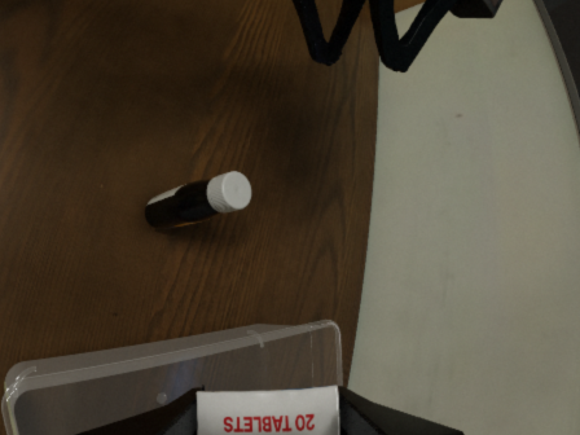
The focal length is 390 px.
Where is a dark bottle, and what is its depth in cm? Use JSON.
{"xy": [185, 211], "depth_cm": 30.8}
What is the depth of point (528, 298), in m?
0.415
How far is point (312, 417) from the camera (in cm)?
12.5
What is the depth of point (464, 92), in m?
0.566
